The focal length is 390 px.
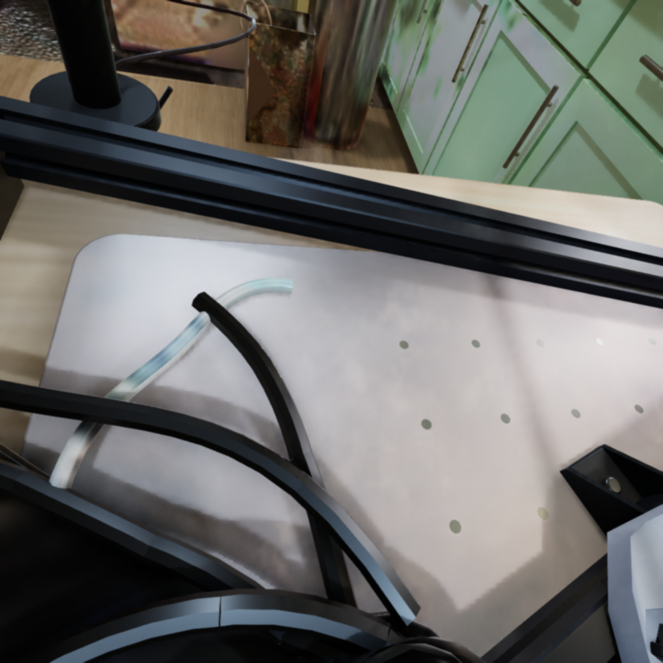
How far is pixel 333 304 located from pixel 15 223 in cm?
16.3

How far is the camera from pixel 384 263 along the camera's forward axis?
0.217 meters

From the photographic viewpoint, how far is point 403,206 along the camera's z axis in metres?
0.219

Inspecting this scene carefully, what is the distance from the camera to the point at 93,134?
0.638 feet

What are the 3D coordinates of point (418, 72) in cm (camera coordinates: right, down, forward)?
(34.1, -101.3, 152.4)

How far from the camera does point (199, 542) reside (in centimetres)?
12.6

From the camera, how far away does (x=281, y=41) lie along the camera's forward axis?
51.34 inches

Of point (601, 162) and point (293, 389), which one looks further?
point (601, 162)

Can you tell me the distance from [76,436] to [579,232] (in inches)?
10.64

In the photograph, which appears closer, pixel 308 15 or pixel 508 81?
pixel 508 81

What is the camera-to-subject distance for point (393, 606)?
0.332 feet

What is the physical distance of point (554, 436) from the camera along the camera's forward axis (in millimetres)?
178

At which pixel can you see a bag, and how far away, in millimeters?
(277, 54), 1334 millimeters

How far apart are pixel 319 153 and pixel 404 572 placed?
1713mm

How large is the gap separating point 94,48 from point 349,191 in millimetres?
154

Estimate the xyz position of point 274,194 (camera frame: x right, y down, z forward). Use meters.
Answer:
(-0.028, -0.068, 0.193)

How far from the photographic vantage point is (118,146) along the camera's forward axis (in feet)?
0.613

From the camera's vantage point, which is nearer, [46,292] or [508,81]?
[46,292]
